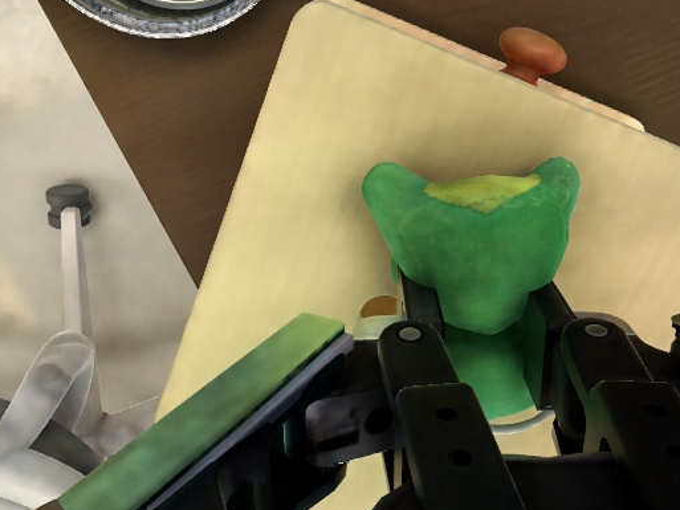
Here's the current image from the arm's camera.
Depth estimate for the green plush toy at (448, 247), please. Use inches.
Roughly 5.5 inches from the viewpoint.
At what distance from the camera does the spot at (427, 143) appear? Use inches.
Around 6.6 inches.
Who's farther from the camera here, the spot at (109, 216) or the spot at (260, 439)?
That's the spot at (109, 216).
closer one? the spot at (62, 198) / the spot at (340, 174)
The spot at (340, 174), by the look of it.
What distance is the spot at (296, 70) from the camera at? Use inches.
Approximately 6.4 inches.
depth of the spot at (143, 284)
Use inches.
Approximately 43.2 inches.
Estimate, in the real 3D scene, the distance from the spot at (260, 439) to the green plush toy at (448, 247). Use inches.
roughly 2.3 inches
